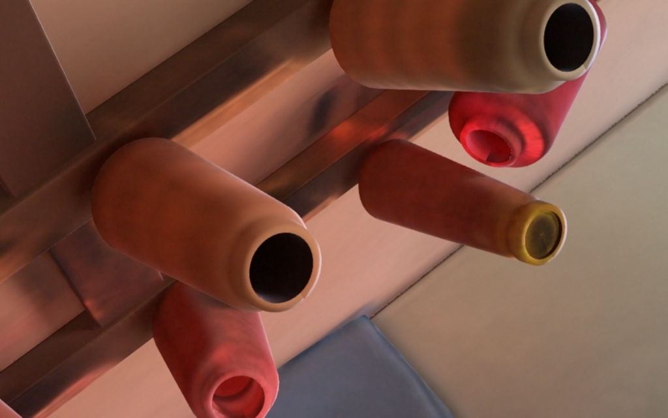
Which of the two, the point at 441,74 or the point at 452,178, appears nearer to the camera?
the point at 441,74

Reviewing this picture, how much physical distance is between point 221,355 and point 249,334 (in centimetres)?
2.0

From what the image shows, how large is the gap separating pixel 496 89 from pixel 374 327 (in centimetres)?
41.5

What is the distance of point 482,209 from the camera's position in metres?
0.46

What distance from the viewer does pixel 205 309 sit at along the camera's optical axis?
1.499 ft

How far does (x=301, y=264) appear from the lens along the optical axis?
0.32 metres

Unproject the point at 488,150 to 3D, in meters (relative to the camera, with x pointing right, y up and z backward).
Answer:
(0.065, 0.025, -0.478)

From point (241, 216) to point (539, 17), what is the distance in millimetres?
102

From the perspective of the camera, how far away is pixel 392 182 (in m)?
0.50

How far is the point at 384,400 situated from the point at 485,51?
0.41 m

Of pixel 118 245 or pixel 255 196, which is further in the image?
pixel 118 245

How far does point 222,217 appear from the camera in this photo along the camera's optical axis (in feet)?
1.02

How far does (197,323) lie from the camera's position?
1.472 ft

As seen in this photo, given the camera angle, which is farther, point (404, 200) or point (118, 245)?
point (404, 200)

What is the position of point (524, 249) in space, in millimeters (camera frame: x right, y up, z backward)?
(75, -16, -443)

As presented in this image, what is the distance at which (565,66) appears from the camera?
1.109 feet

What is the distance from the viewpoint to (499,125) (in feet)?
1.50
